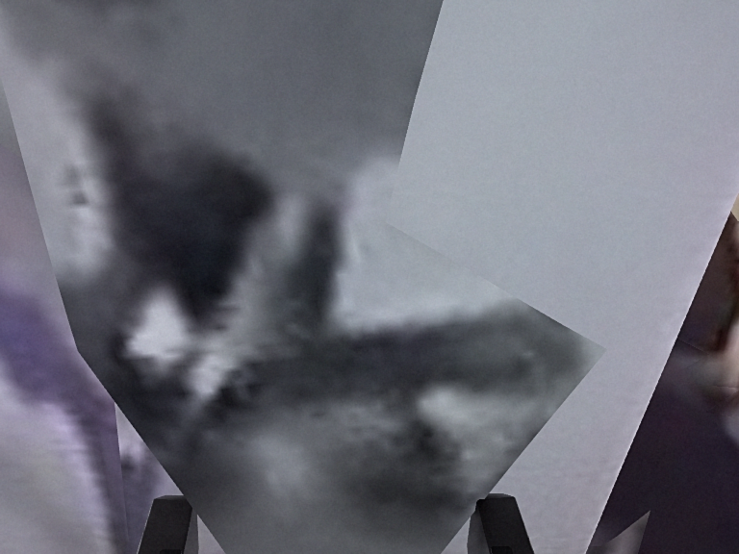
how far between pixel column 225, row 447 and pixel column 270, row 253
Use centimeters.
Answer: ~4.1 centimetres
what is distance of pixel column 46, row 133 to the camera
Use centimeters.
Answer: ~12.6 centimetres
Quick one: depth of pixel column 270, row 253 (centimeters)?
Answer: ~13.8 centimetres
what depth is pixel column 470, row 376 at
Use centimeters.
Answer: ~15.6 centimetres
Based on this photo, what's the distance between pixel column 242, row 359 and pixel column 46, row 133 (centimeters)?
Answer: ~4.8 centimetres
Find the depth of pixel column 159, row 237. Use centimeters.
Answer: ~13.4 centimetres
